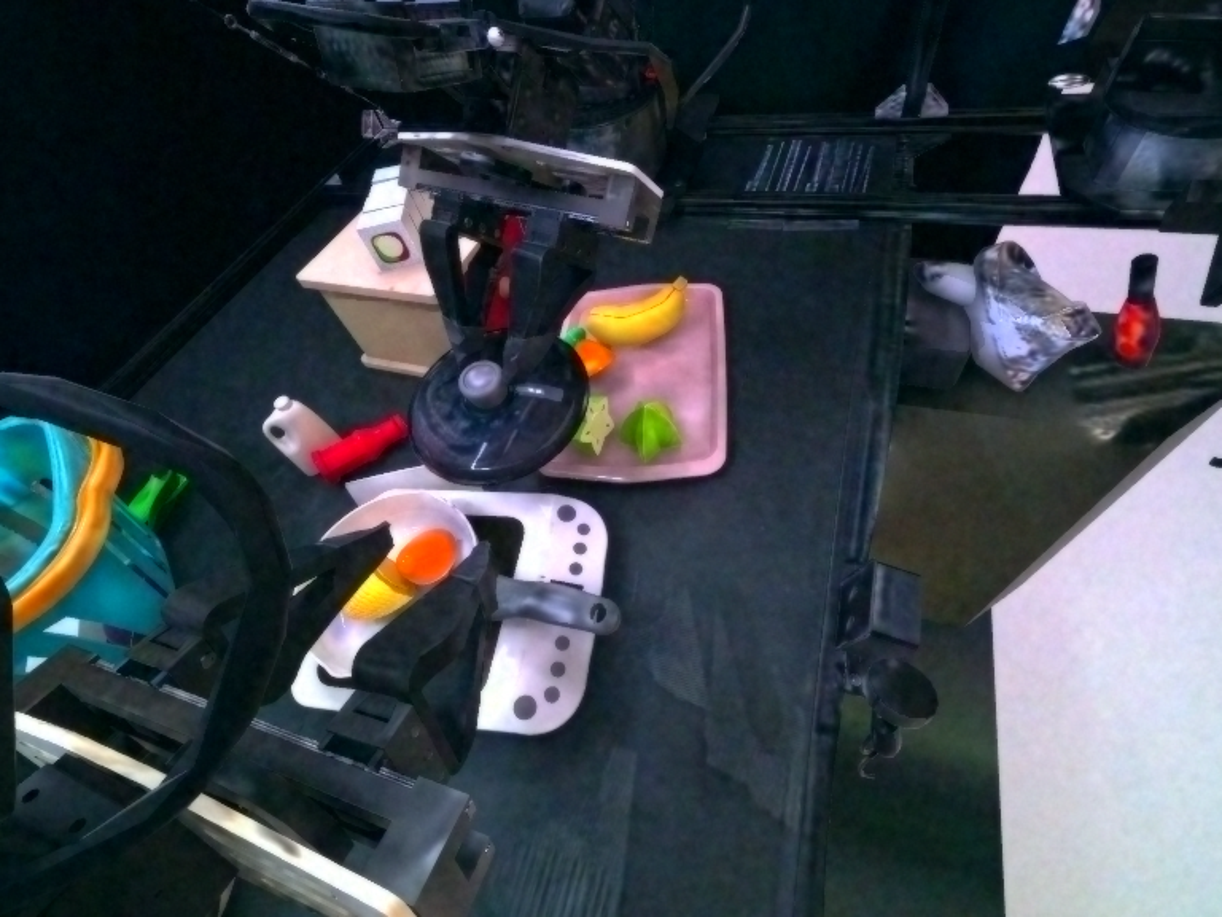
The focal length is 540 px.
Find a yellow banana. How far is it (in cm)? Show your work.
Position in the image: (664, 316)
Edges: (592, 335), (685, 301)
Size in the image = √((685 - 592)² + (335 - 301)²) = 99 px
Physical size ≈ 8.6 cm
Distance from the camera = focal length × physical size / size in the image = 540 × 8.6 / 99 = 46.9 cm
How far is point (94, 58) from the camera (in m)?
0.53
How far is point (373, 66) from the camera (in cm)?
19.4
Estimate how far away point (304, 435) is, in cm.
44.8
